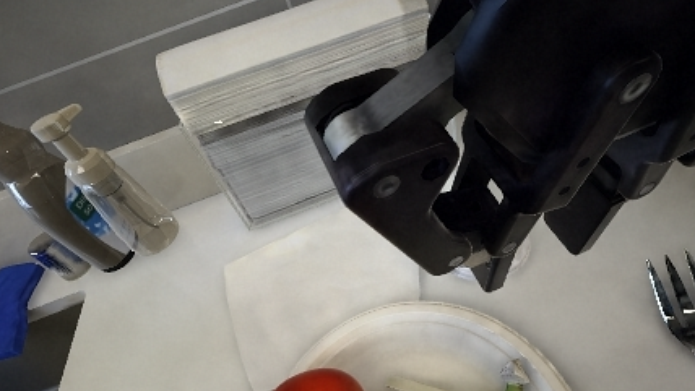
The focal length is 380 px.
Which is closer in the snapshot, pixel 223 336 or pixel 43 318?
pixel 223 336

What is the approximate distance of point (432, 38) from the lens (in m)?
0.074

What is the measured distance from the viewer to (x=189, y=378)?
35.0 centimetres

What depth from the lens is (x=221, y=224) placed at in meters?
0.498

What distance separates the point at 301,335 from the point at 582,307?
0.242m

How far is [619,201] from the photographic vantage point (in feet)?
0.412

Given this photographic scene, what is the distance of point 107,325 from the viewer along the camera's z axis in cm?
42.5

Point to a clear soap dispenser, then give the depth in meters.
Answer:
(120, 192), 0.438 meters

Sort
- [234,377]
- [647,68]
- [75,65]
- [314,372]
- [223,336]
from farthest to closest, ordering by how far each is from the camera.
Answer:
[75,65]
[223,336]
[234,377]
[314,372]
[647,68]

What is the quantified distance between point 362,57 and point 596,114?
331 mm

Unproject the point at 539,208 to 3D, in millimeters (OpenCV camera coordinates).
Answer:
(46, 3, 91)

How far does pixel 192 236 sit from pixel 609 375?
45.9cm

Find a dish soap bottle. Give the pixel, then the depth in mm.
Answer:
[43, 182], 403 mm

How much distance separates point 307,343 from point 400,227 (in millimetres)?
290

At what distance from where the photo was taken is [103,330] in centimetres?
42.2

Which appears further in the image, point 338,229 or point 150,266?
point 150,266

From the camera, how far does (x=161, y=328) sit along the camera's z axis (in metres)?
0.402

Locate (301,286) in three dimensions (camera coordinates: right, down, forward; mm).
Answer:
(-47, 94, 389)

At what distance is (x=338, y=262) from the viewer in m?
0.399
